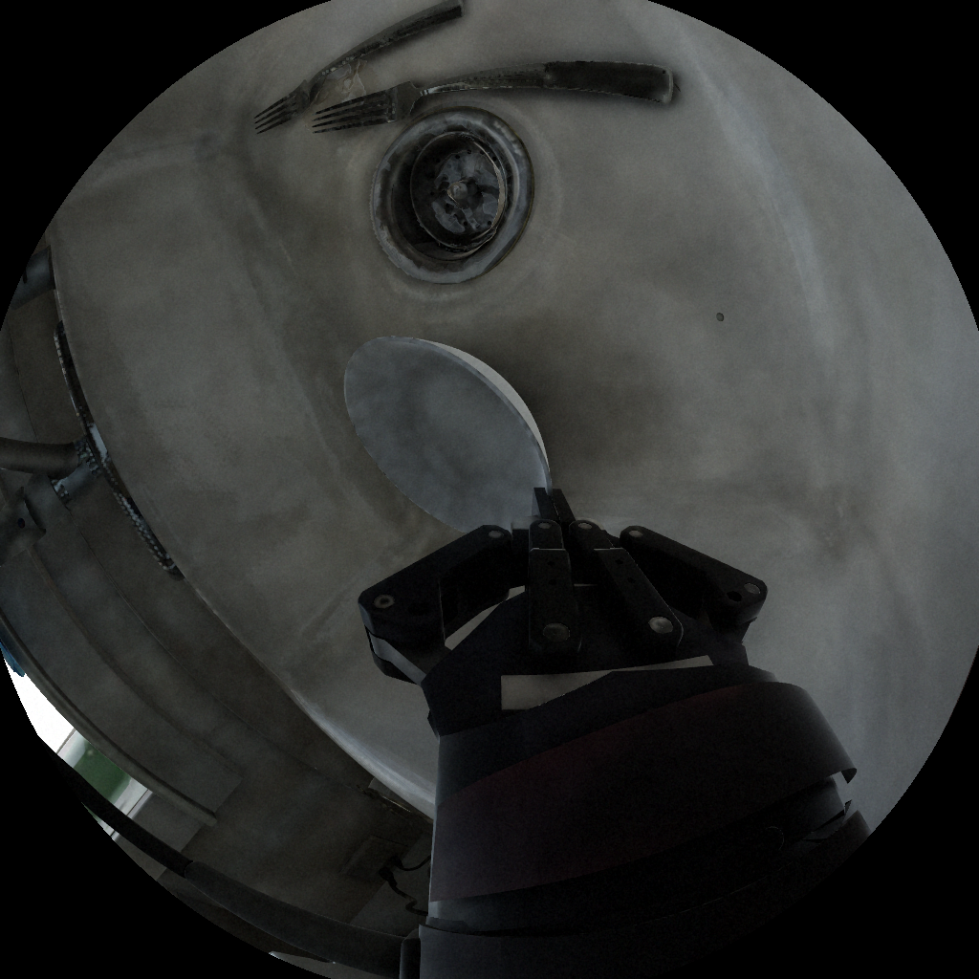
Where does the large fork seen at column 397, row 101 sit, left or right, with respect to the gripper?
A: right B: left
B
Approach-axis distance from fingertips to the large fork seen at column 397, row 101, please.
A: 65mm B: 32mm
B
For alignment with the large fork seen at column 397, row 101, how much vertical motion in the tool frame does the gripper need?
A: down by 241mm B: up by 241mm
B
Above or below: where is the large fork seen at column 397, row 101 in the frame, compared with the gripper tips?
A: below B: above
B
